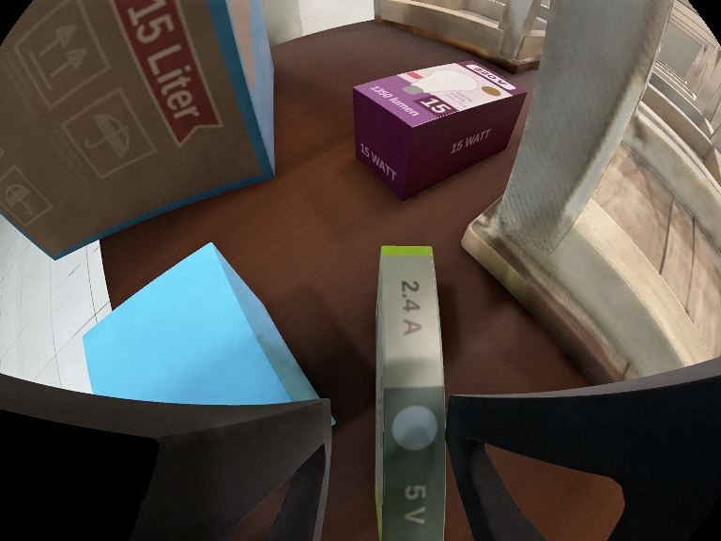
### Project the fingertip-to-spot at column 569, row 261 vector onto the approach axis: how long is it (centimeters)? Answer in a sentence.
Projected onto the approach axis, the distance from the fingertips to the spot at column 569, row 261 comes to 6.7 cm.

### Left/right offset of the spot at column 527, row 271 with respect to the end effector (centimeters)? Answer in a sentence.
For the fingers to line up with the spot at column 527, row 271, the hand should shift 9.6 cm right.

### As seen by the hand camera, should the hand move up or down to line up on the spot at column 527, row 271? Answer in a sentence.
To point right at the spot at column 527, row 271, the image-frame shift for the gripper is up.

